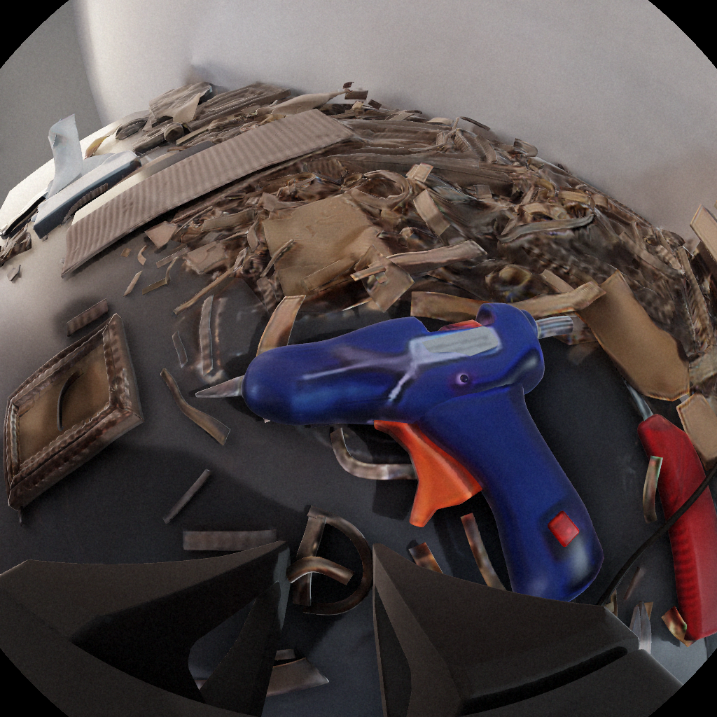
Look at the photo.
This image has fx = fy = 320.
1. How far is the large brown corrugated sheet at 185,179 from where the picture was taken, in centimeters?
Close to 19.7cm.
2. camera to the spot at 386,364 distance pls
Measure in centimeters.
About 9.4cm from the camera.
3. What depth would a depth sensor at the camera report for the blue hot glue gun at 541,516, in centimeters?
It's roughly 7.0cm from the lens.
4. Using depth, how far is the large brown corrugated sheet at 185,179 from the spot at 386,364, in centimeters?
Approximately 22.7cm.
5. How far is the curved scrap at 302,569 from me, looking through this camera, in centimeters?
Around 7.5cm.
